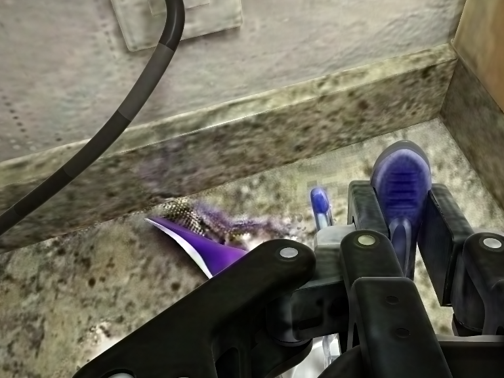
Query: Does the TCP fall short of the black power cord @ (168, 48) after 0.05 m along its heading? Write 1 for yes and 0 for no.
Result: 1
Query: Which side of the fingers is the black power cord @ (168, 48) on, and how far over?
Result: 9 cm left, approximately.
